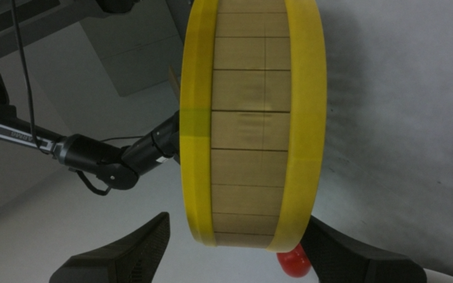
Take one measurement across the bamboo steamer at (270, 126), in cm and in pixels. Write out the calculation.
Real size ≈ 6.5 cm
Opposite edges: (179, 126), (325, 126)
Apparent size = 325 - 179 = 146 px
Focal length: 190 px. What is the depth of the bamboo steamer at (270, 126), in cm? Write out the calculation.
Depth = focal length * real size / apparent size = 190 * 6.5 / 146 = 8.5 cm
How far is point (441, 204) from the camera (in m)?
0.133
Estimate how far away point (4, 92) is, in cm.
32.4
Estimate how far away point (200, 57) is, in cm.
8.6
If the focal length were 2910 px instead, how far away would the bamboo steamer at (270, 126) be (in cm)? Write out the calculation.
Depth = focal length * real size / apparent size = 2910 * 6.5 / 146 = 129.6 cm
